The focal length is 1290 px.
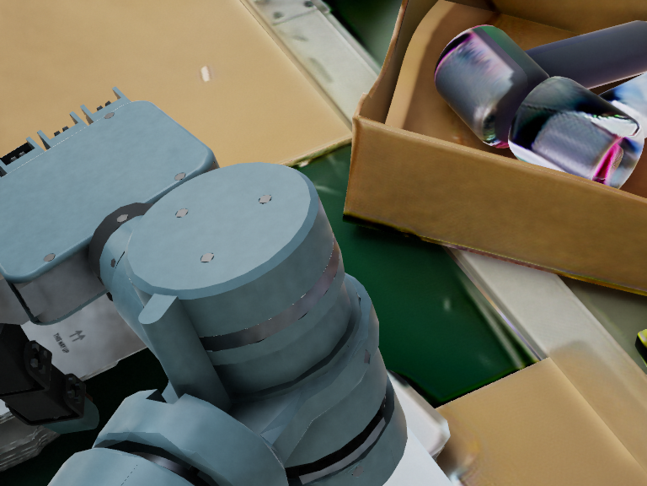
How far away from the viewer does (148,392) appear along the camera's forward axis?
0.379m

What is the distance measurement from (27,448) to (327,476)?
288 millimetres

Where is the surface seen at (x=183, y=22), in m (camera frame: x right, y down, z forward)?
(-0.099, -0.156, 0.914)

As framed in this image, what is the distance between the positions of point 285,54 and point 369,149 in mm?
184

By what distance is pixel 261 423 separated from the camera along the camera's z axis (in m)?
0.385

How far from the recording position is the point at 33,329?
2.231ft

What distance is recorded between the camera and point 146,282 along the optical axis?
379mm

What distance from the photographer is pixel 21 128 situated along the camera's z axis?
843 mm

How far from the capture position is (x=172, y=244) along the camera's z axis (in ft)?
1.276

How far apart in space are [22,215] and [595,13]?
460 millimetres

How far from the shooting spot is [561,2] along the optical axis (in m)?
0.887

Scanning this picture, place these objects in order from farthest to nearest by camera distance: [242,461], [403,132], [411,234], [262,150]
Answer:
[262,150] → [411,234] → [403,132] → [242,461]

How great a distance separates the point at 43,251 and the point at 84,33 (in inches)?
15.08

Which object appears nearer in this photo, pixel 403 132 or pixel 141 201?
pixel 141 201

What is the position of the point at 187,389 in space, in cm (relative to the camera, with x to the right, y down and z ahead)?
(-4.0, 4.3, 37.9)

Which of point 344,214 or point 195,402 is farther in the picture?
point 344,214

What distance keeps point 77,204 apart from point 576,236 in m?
0.288

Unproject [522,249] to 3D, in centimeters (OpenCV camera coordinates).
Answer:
(11.4, 0.4, 74.0)

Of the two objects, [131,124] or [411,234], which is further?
[411,234]

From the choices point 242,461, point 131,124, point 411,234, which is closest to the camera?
point 242,461

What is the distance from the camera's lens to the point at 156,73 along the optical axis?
2.876ft

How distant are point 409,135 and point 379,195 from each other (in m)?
0.050

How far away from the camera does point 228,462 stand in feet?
1.187
